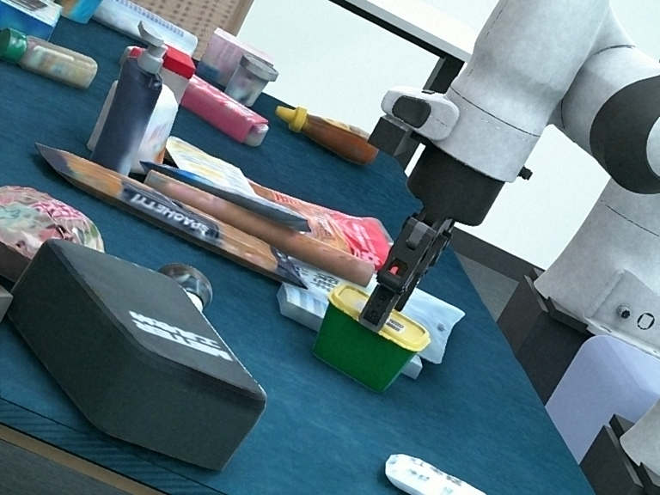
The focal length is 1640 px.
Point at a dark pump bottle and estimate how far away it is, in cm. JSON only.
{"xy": [115, 145], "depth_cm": 159.3}
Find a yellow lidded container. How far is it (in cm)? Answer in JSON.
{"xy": [377, 359], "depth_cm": 141.5}
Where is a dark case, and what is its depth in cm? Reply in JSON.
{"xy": [102, 315], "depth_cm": 108.6}
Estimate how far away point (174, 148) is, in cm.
176.5
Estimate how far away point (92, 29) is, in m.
2.225
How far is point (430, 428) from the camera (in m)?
1.415
